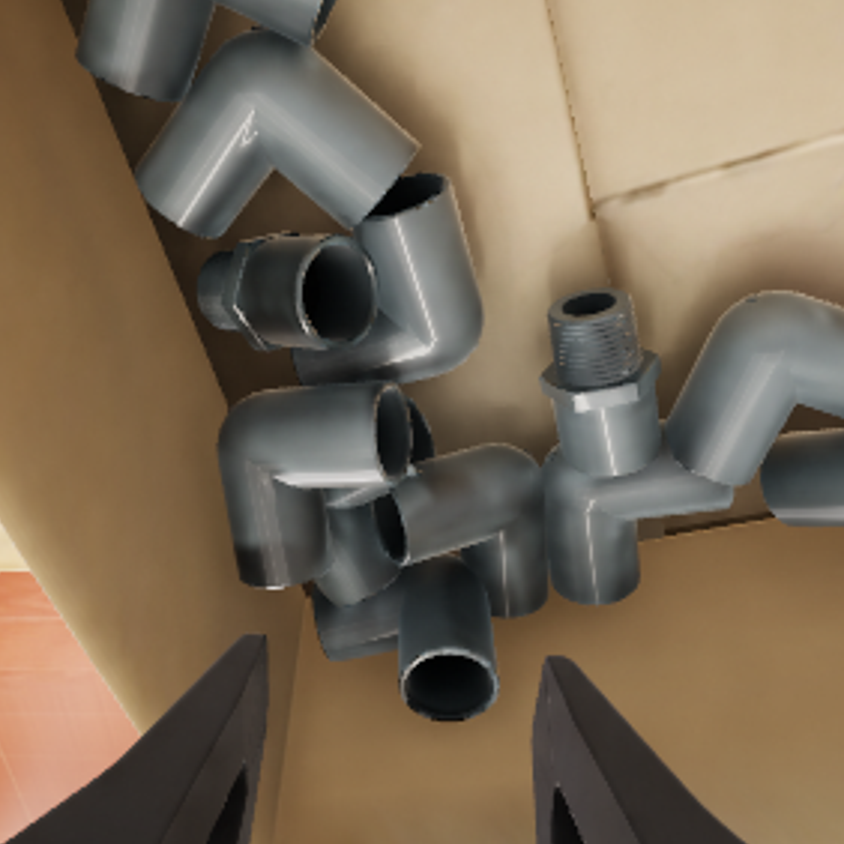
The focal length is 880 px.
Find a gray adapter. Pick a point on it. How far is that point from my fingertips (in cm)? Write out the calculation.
Where the fingertips would meet: at (402, 684), depth: about 11.0 cm
Gray adapter: at (621, 411), depth: about 21.4 cm
Ahead = object depth - fingertip depth = 21.4 - 11.0 = 10.4 cm
Right of the fingertips: about 5.9 cm
Down from the fingertips: about -3.4 cm
Total distance = sqrt(ahead^2 + right^2 + down^2) = sqrt(10.4^2 + 5.9^2 + (-3.4)^2) = 12.4 cm
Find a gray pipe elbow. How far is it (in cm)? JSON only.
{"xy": [827, 363], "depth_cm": 20.3}
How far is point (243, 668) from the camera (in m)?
0.096
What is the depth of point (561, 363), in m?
0.218
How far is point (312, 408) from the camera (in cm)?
20.6
